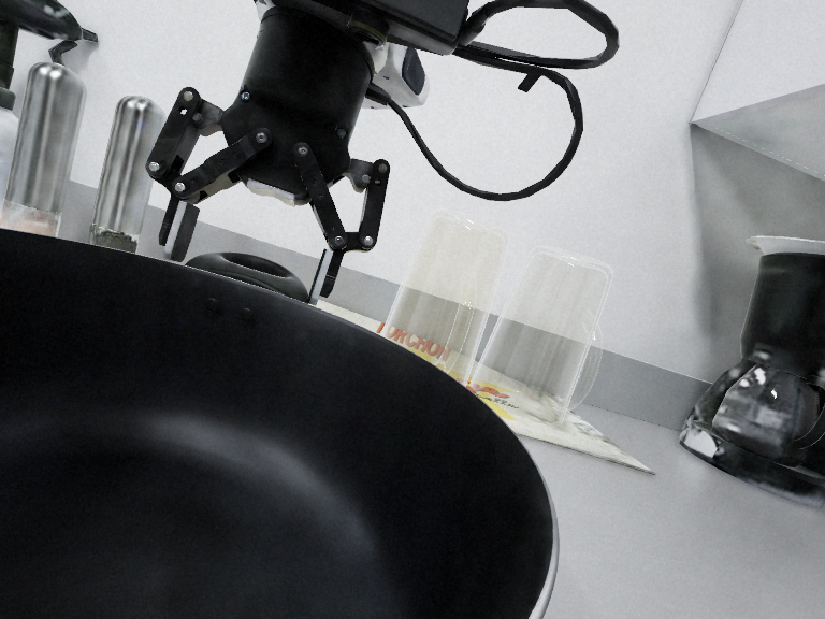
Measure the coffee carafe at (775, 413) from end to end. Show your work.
Real size ≈ 11.9 cm
Edge pixels: (755, 454), (794, 376)
Size in pixels = √((794 − 755)² + (454 − 376)²) = 87 px
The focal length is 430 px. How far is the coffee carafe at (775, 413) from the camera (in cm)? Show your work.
Depth = focal length × real size / size in pixels = 430 × 11.9 / 87 = 58.8 cm
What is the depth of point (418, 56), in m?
0.309
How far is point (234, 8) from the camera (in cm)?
59.7
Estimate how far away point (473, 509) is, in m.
0.153
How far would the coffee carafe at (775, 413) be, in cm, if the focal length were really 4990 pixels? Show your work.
Depth = focal length × real size / size in pixels = 4990 × 11.9 / 87 = 682.5 cm
